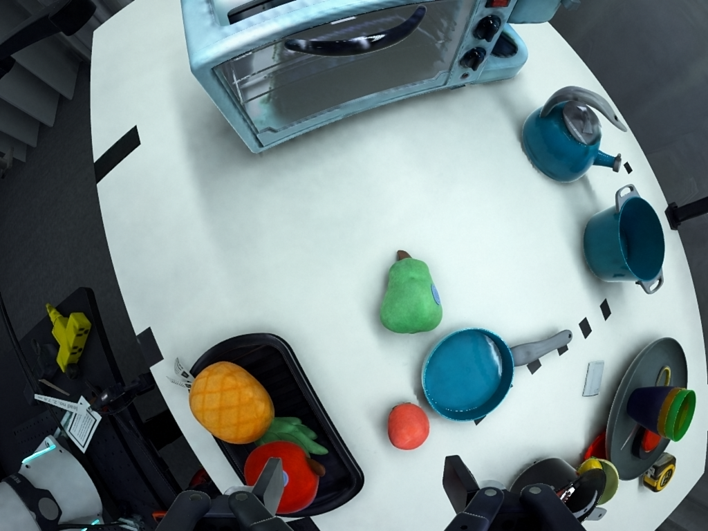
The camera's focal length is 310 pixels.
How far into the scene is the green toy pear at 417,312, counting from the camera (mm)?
The camera is 298 millimeters from the green toy pear at 417,312.
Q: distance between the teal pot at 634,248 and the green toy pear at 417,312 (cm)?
Approximately 37.9 centimeters.
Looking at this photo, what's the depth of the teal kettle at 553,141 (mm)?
The teal kettle at 553,141 sits about 323 millimeters away.
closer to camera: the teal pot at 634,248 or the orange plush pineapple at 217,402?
The orange plush pineapple is the nearer one.
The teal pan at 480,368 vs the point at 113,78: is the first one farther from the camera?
no
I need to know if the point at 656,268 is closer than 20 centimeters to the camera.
no
